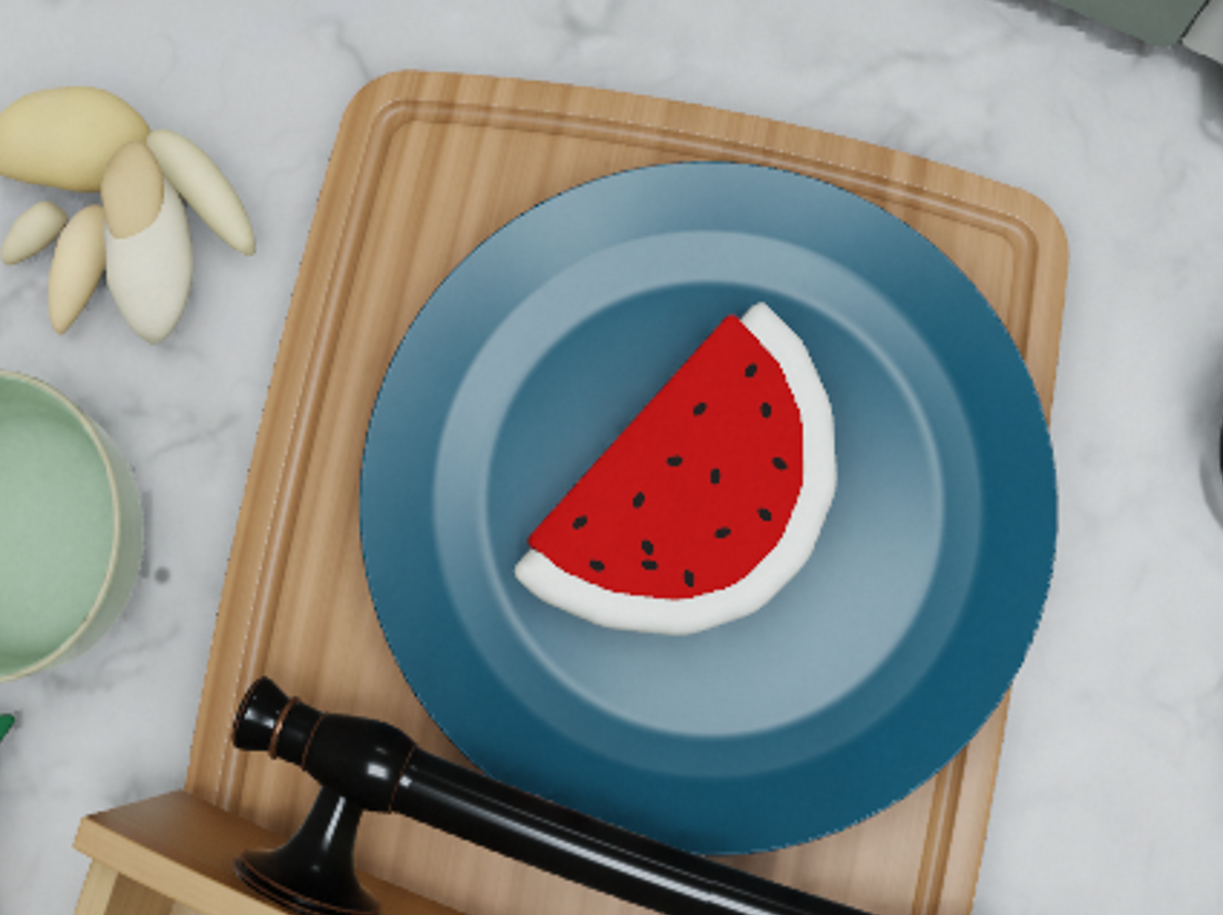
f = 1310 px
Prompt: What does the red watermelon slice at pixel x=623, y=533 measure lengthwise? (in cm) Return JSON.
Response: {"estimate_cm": 11.5}

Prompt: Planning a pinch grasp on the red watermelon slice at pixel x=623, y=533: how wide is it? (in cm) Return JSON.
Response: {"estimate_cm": 7.6}

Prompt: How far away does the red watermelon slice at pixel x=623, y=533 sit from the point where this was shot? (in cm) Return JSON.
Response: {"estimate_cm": 44.1}

